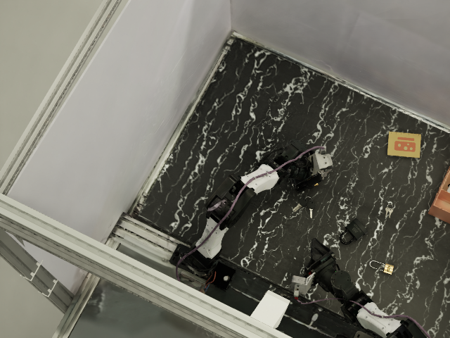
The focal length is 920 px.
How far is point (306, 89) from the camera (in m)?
3.070
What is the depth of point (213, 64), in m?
3.149
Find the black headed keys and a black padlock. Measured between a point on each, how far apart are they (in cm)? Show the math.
Black headed keys: pixel (307, 203), depth ≈ 293.7 cm
Black padlock: pixel (356, 230), depth ≈ 288.8 cm
Offset across the image ≈ 17.2 cm
Depth offset = 293.7 - 288.8 = 4.9 cm
Total distance = √(offset across the image² + depth offset²) = √(17.2² + 4.9²) = 17.9 cm
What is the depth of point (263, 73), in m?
3.092
